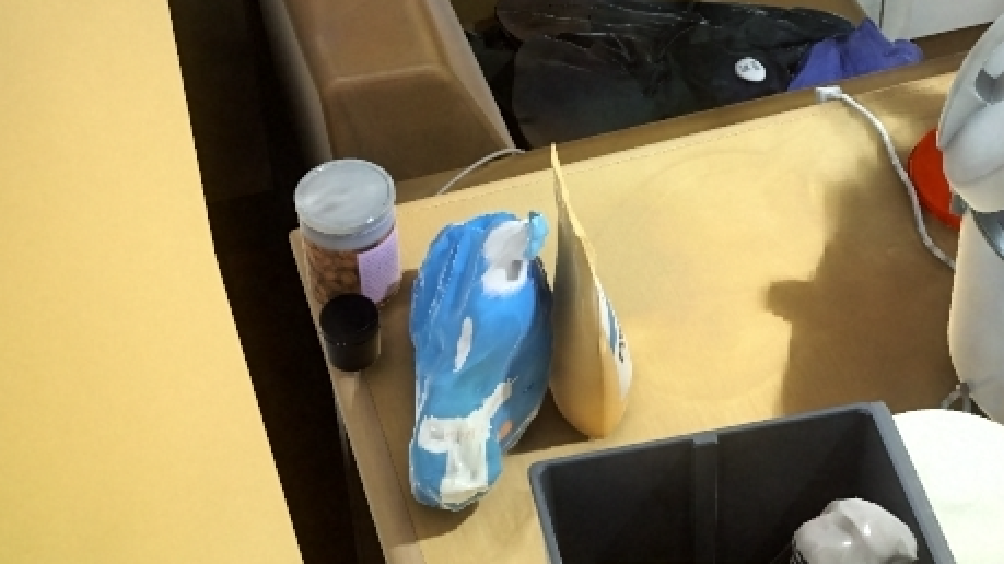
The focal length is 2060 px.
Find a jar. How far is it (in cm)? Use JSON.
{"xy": [370, 269], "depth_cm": 179.4}
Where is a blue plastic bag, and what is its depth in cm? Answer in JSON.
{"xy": [458, 462], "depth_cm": 161.0}
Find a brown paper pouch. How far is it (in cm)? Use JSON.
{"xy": [604, 381], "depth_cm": 164.8}
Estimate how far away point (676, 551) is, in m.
1.326
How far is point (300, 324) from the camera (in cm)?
286.8
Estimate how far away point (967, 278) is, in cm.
166.2
